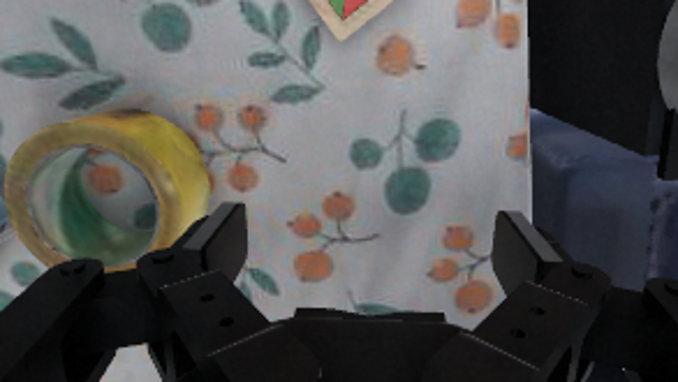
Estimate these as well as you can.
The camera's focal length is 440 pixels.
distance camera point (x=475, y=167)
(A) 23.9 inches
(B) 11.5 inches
B
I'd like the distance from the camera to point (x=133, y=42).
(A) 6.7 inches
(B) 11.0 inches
B
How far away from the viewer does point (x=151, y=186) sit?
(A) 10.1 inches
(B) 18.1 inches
A
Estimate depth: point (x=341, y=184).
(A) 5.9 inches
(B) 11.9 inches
B
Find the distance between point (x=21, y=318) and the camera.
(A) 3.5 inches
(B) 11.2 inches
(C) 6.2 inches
A
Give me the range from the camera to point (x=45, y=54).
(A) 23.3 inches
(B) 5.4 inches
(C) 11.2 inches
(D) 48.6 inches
C
